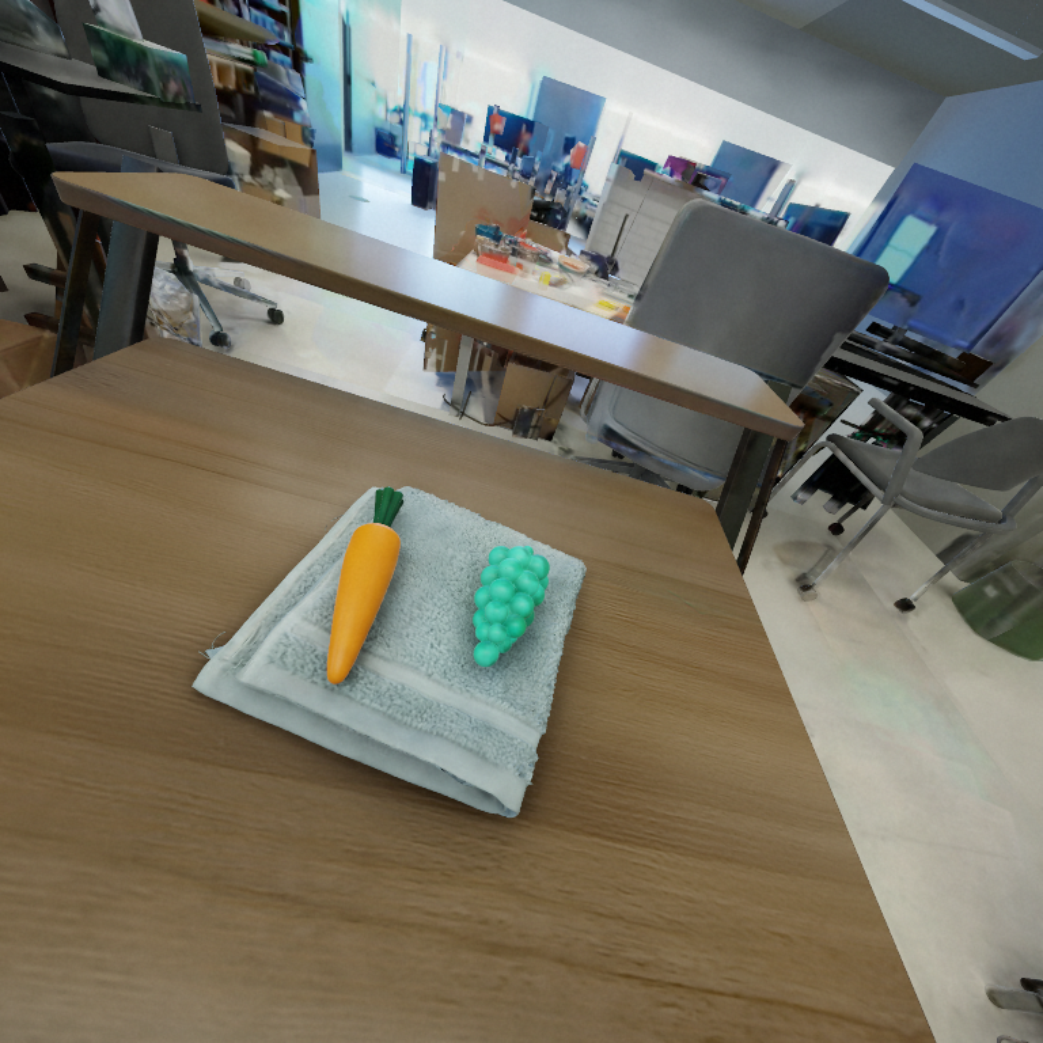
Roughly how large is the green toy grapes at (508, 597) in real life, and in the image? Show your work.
Actual size ≈ 7.4 cm
Edge pixels: (487, 666), (525, 546)
Apparent size = √((525 - 487)² + (666 - 546)²) = 126 px
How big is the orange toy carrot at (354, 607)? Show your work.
Actual size ≈ 12.4 cm
Edge pixels: (330, 681), (393, 490)
Apparent size = √((393 - 330)² + (681 - 490)²) = 201 px
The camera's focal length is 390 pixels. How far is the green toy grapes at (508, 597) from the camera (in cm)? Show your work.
Distance = focal length · actual size / apparent size = 390 · 7.4 / 126 = 22.9 cm
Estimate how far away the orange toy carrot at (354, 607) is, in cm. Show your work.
Distance = focal length · actual size / apparent size = 390 · 12.4 / 201 = 24.1 cm
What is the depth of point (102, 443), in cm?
28.9
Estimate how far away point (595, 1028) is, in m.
0.156
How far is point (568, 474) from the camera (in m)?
0.431
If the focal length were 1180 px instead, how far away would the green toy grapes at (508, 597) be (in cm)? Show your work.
Distance = focal length · actual size / apparent size = 1180 · 7.4 / 126 = 69.3 cm
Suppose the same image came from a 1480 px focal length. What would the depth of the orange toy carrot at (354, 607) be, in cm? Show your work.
Distance = focal length · actual size / apparent size = 1480 · 12.4 / 201 = 91.3 cm
